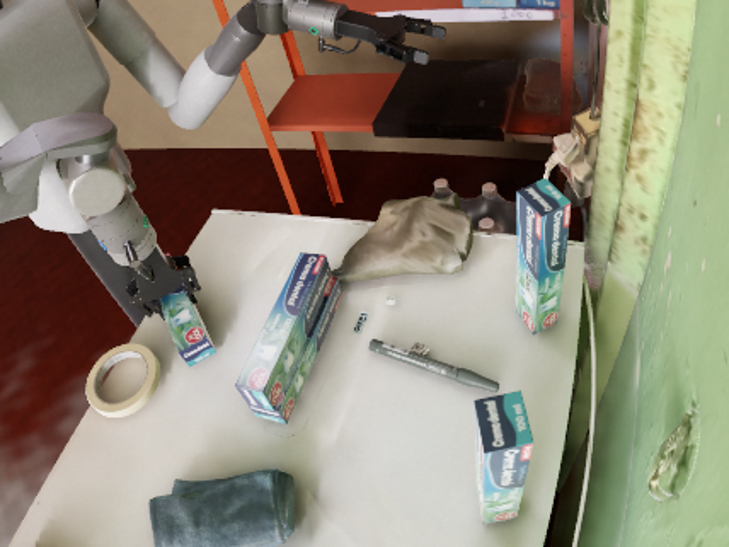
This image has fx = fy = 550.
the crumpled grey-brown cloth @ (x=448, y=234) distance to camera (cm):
64
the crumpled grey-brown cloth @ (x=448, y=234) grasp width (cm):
9
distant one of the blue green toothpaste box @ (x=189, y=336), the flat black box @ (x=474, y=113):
flat black box
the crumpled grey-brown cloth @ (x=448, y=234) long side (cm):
14
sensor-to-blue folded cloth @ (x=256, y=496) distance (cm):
49
